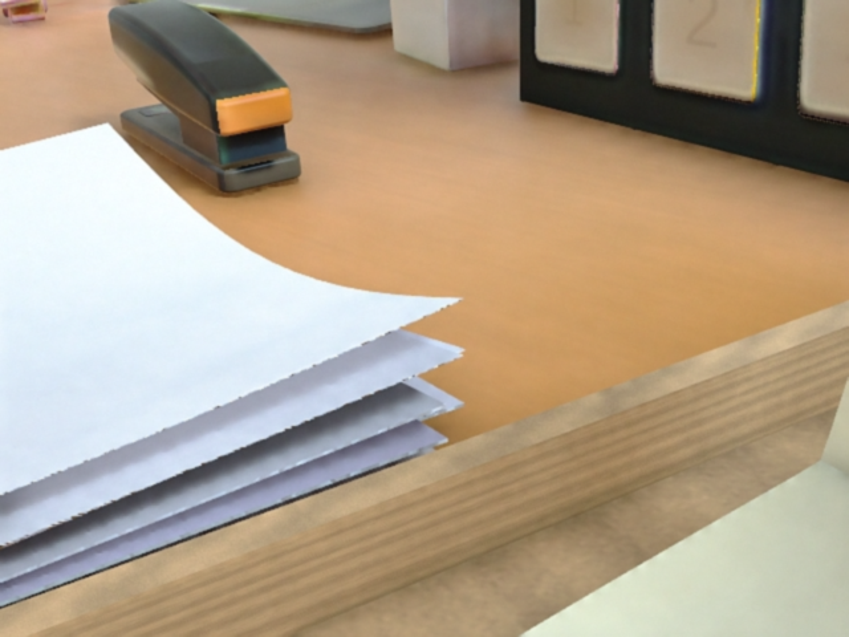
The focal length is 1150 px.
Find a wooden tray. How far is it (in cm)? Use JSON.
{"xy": [236, 575], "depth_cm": 16.4}
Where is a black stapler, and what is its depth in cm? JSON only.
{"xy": [204, 130], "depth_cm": 40.6}
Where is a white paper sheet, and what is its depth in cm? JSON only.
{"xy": [147, 341], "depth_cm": 25.2}
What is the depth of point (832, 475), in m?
0.17
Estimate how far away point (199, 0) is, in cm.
79.4
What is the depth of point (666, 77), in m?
0.42
